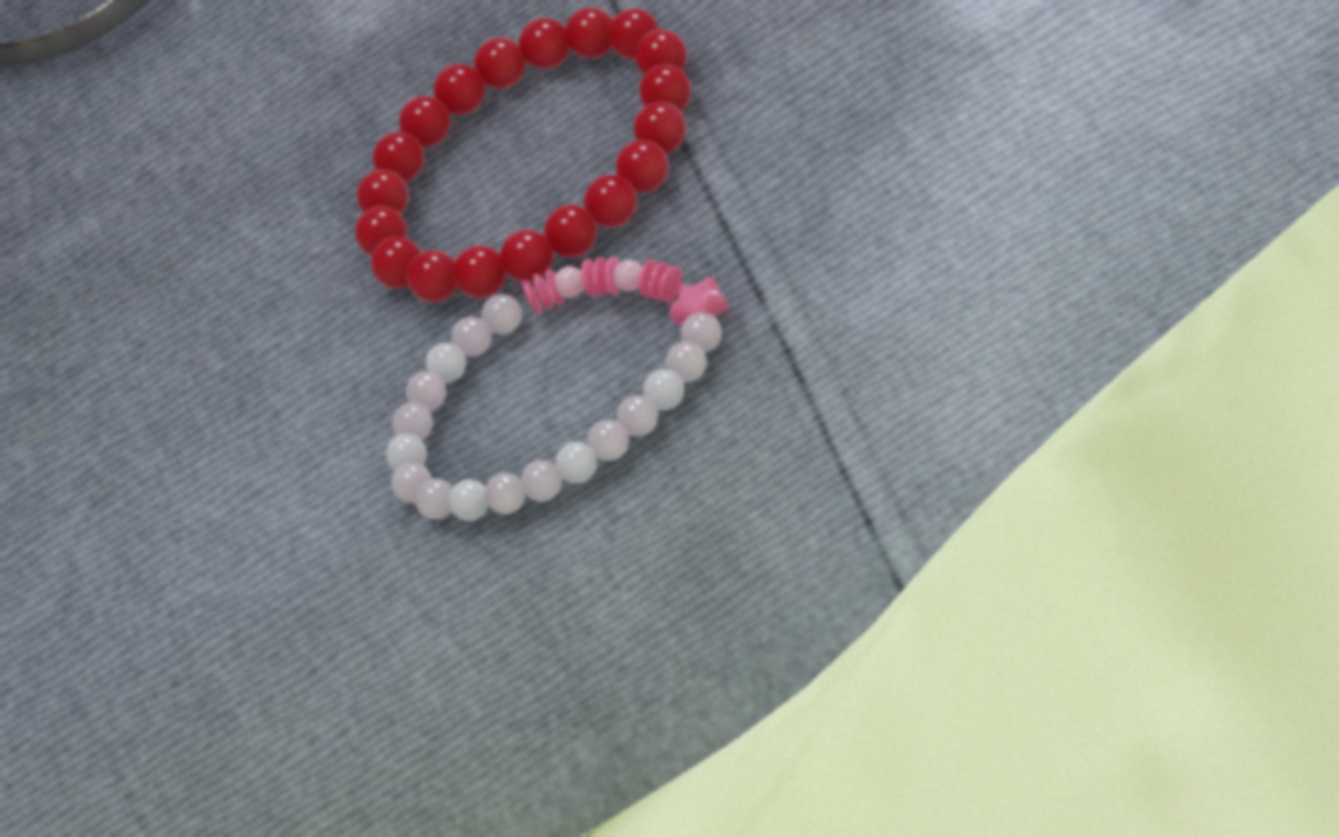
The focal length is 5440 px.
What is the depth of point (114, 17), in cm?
106.0
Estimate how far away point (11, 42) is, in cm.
106.3
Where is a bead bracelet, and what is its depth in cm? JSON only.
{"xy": [578, 467], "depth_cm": 94.6}
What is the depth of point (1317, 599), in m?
0.77
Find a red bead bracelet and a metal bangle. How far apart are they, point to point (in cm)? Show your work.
Red bead bracelet: at (429, 266), depth ≈ 98.5 cm
Metal bangle: at (32, 53), depth ≈ 106.3 cm
Difference in the image plane ≈ 9.2 cm
Depth difference = 106.3 - 98.5 = 7.8 cm
Distance = √(difference in the image plane² + depth difference²) = √(9.2² + 7.8²) = 12.1 cm
